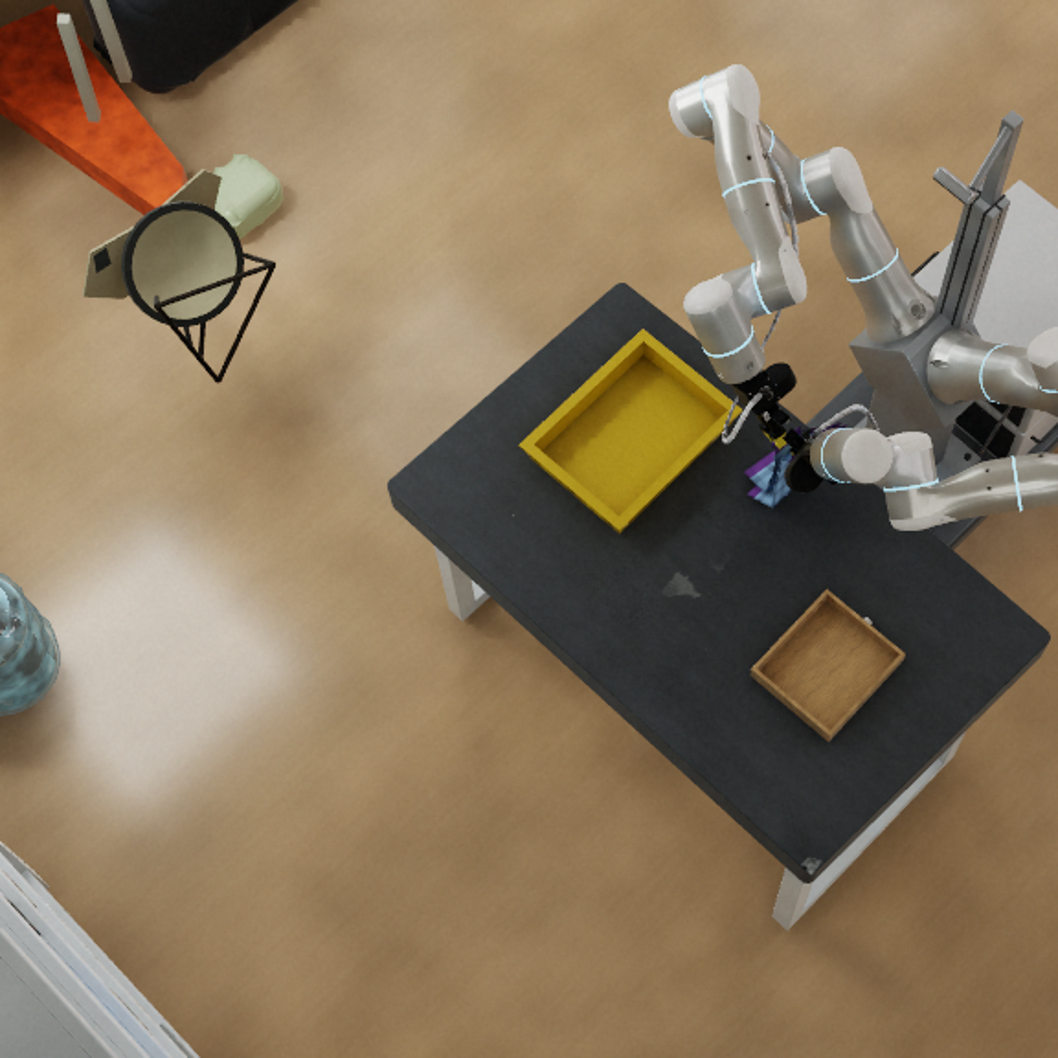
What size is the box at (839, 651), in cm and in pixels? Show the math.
True size ≈ 25.0 cm
Edges: (788, 707), (869, 619)
Apparent size = √((869 - 788)² + (707 - 619)²) = 120 px
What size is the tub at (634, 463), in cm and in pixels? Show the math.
True size ≈ 38.4 cm
Edges: (568, 490), (691, 367)
Apparent size = √((691 - 568)² + (490 - 367)²) = 174 px
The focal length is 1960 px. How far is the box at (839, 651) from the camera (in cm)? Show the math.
Depth = focal length · true size / apparent size = 1960 · 25.0 / 120 = 408.3 cm
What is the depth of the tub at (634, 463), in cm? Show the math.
Depth = focal length · true size / apparent size = 1960 · 38.4 / 174 = 432.6 cm
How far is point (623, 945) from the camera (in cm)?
449.3
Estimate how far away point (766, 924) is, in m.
4.523
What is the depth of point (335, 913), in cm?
450.1
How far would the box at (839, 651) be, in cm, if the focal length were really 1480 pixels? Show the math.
Depth = focal length · true size / apparent size = 1480 · 25.0 / 120 = 308.3 cm
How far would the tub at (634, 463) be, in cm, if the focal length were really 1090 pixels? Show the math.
Depth = focal length · true size / apparent size = 1090 · 38.4 / 174 = 240.6 cm
